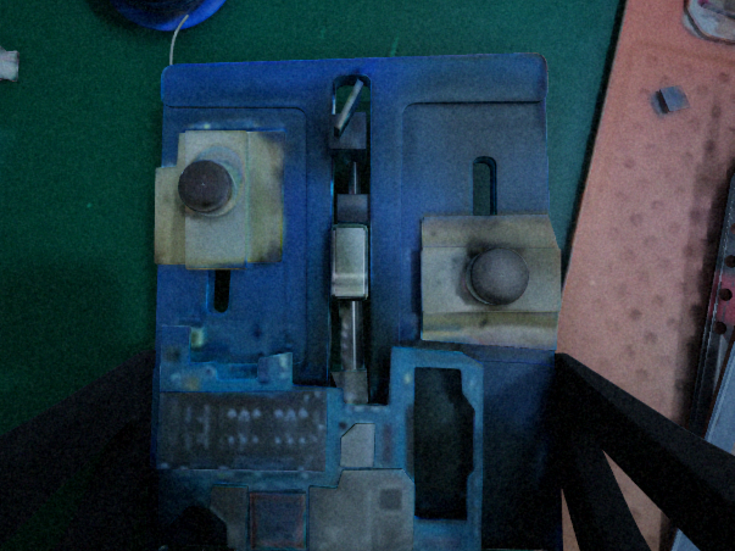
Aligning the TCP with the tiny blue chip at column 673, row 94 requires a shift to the right.
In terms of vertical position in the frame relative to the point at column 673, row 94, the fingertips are further down.
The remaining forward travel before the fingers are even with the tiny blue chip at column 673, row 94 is 2.3 inches.
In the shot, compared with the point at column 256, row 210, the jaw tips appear lower.
